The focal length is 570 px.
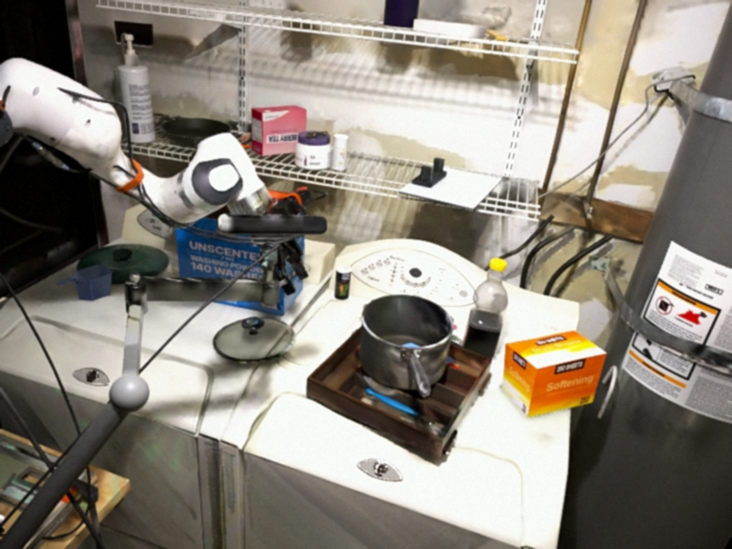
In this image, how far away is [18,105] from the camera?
0.834 metres

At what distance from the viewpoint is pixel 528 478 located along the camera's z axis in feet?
3.544

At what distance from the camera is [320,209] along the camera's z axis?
1.931 metres

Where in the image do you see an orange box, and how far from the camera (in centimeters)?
(548, 388), 118.2 centimeters

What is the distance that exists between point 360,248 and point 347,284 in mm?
127

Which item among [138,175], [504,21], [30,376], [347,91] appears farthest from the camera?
[347,91]

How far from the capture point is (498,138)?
5.493ft

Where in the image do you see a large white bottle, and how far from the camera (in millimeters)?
(138,107), 1594 millimeters

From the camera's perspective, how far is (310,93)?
1.769m

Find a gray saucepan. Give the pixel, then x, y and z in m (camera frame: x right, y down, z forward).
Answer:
(417, 370), at (0.094, 0.173, 1.022)

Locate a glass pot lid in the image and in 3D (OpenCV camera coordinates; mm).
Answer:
[260, 338], at (-247, 151, 1328)

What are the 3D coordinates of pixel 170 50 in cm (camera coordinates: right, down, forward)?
(-63.0, -72.2, 182.3)

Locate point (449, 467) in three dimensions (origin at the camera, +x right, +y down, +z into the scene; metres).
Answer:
(0.162, 0.376, 1.103)

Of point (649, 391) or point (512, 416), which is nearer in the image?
point (512, 416)

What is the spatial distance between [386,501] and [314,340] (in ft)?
1.368

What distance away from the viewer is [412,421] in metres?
1.136

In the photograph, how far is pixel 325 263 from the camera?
1650mm

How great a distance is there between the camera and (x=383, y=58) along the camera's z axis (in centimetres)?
166.5

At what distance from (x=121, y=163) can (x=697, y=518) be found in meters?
1.579

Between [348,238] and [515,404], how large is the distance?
0.908m

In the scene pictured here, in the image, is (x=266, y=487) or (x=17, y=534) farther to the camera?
(x=266, y=487)

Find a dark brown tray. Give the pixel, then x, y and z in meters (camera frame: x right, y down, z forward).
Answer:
(336, 392), at (-0.059, 0.238, 1.147)
